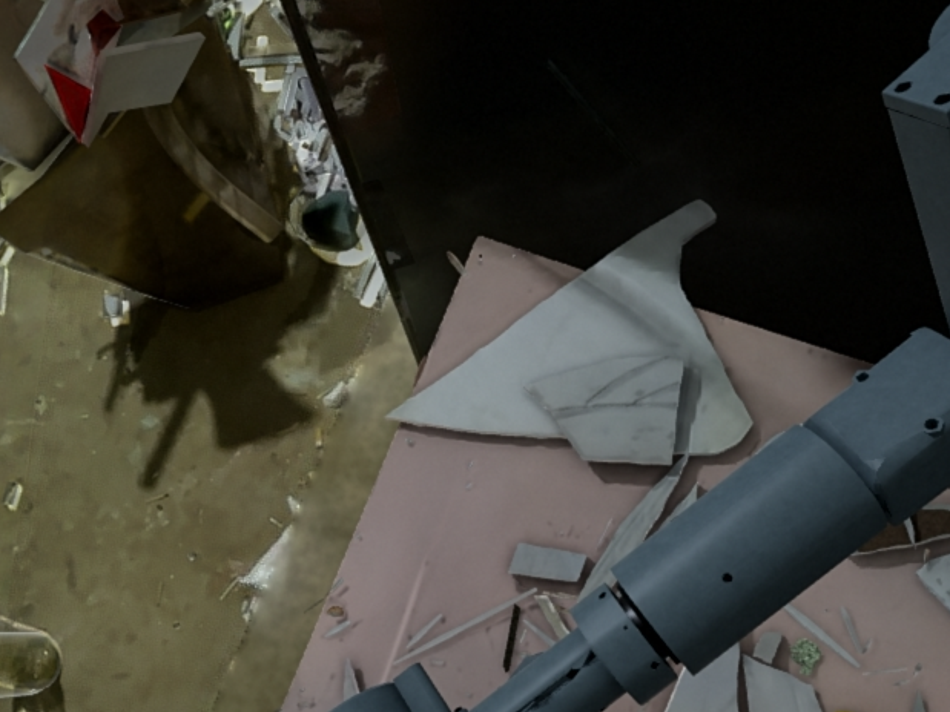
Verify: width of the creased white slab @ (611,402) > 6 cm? Yes.
